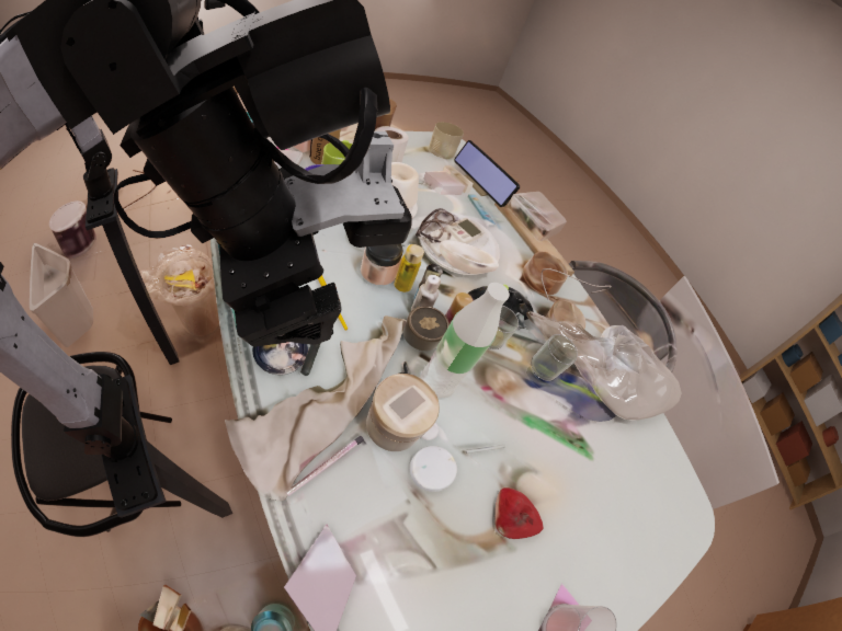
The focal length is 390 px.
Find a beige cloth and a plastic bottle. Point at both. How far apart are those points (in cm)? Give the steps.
Beige cloth: pixel (326, 416), depth ≈ 53.5 cm
Plastic bottle: pixel (447, 373), depth ≈ 53.9 cm
Offset in the image plane ≈ 18.8 cm
Depth offset = 53.9 - 53.5 = 0.4 cm
Total distance = √(offset in the image plane² + depth offset²) = √(18.8² + 0.4²) = 18.8 cm
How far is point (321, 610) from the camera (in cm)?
37.1
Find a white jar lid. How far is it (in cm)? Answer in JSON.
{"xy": [435, 474], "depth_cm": 52.3}
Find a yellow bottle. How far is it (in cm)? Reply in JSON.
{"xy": [404, 286], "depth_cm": 71.4}
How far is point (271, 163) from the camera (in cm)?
19.4
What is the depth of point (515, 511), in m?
0.505
